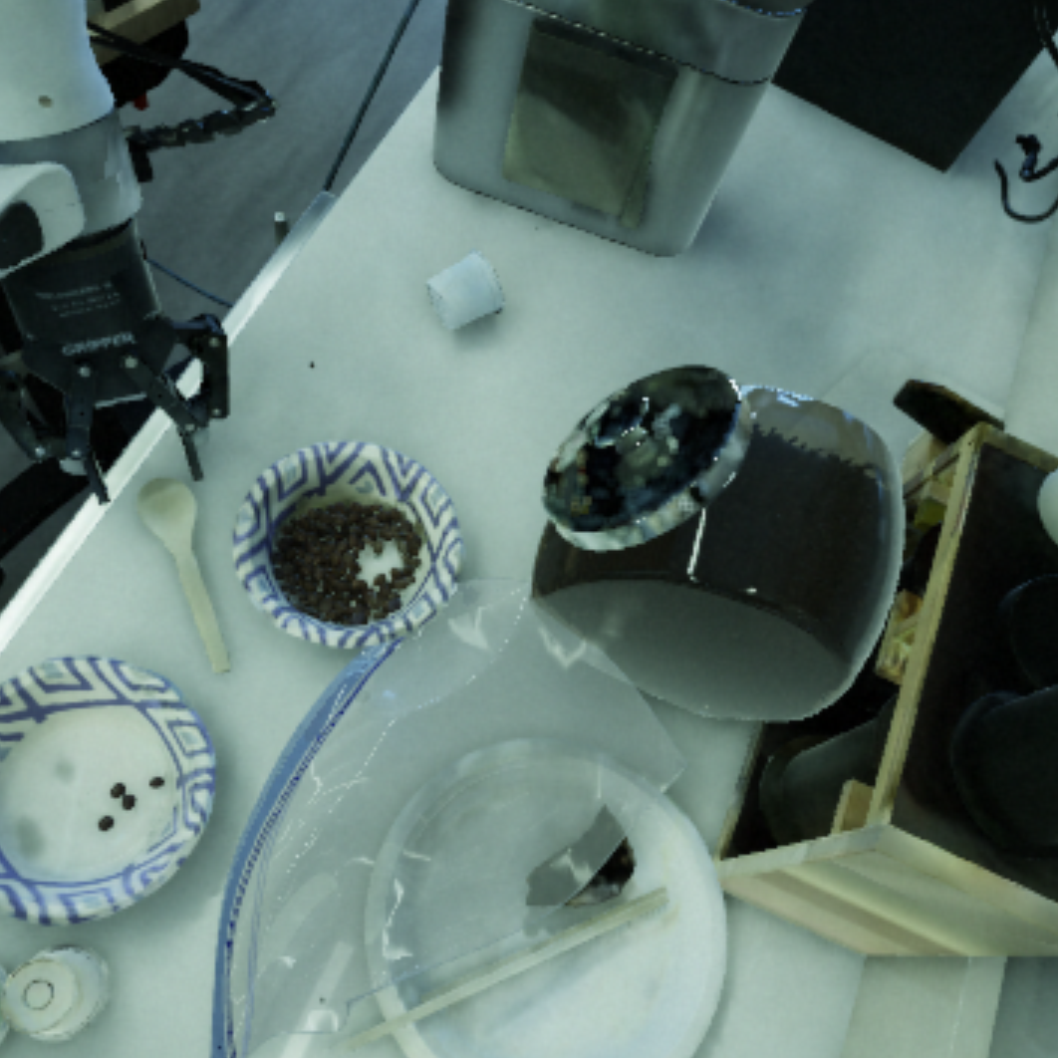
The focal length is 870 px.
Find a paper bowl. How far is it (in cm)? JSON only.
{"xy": [7, 820], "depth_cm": 51.7}
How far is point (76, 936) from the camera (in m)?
0.504
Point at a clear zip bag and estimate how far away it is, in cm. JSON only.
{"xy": [345, 841], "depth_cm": 47.9}
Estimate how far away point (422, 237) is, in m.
0.726
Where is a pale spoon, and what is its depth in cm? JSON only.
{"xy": [162, 515], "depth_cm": 59.9}
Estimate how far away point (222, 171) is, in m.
1.785
